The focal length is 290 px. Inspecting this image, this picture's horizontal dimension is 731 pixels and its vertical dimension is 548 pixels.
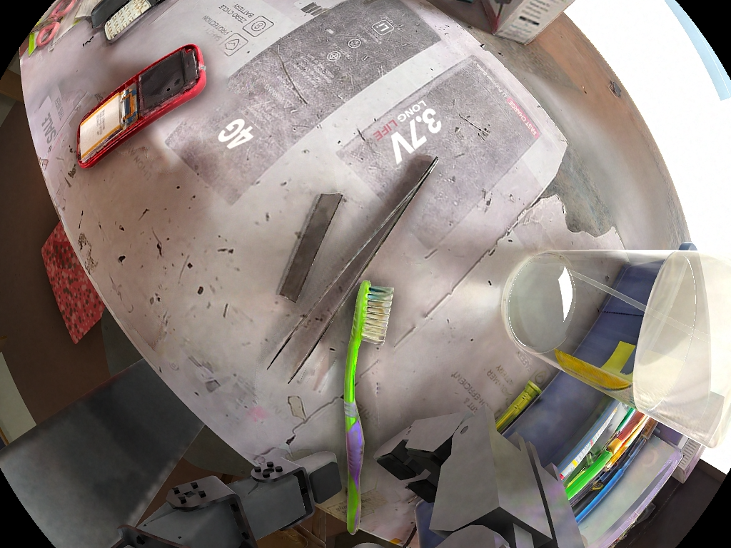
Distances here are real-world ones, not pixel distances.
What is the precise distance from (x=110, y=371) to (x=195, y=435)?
45.1 centimetres

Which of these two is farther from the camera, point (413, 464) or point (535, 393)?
point (535, 393)

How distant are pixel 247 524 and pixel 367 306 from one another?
0.414 ft

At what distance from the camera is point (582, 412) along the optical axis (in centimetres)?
11.6

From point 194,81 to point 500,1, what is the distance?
21.2 centimetres

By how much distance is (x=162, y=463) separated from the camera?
0.733 feet

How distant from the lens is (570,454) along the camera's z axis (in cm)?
9.7

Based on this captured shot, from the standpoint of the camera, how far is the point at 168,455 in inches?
9.44

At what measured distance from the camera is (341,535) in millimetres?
1022

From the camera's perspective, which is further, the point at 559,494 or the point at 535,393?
the point at 535,393

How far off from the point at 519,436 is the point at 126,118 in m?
0.271

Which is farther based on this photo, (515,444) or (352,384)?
(352,384)

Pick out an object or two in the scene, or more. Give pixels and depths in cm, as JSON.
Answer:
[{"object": "black rectangular slab", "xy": [158, 93], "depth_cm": 11.7}, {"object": "small dark metal blade", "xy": [313, 246], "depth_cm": 14.3}, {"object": "open red mobile phone", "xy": [121, 123], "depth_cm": 11.7}, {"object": "toothbrush", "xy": [370, 328], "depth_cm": 13.8}, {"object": "metal tweezers", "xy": [429, 170], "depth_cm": 13.8}]

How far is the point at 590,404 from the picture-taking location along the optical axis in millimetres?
115

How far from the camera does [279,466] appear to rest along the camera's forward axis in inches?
4.75

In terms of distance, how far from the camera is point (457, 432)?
0.091m

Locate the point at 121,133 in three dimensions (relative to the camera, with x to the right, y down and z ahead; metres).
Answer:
(-0.157, -0.090, 0.120)

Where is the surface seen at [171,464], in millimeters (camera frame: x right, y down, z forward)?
(-237, 233, 236)
